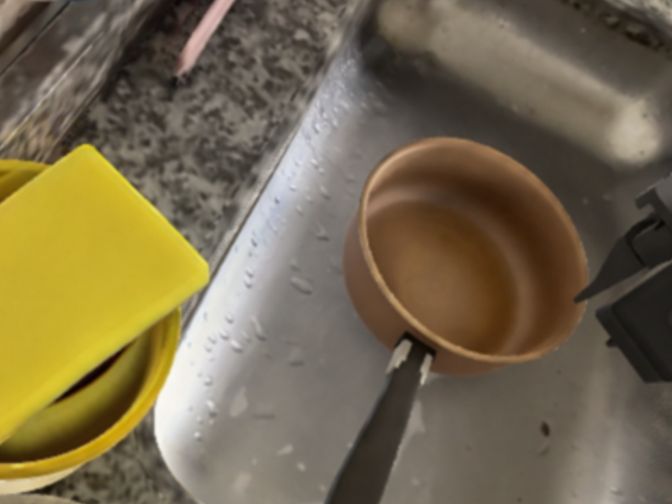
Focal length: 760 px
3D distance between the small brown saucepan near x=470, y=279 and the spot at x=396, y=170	110mm
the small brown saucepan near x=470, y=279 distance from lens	628mm
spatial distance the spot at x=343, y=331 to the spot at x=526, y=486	168mm
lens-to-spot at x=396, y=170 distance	596mm
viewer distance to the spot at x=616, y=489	548mm
